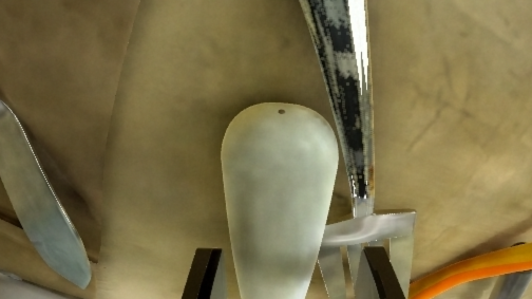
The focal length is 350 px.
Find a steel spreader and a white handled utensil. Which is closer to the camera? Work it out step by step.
Steel spreader: pixel (59, 253), depth ~ 10.0 cm
White handled utensil: pixel (277, 169), depth ~ 7.6 cm
Compare the depths: 7.6 < 10.0
Answer: white handled utensil
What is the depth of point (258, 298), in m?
0.130
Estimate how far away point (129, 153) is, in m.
0.095
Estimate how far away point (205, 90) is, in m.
0.081
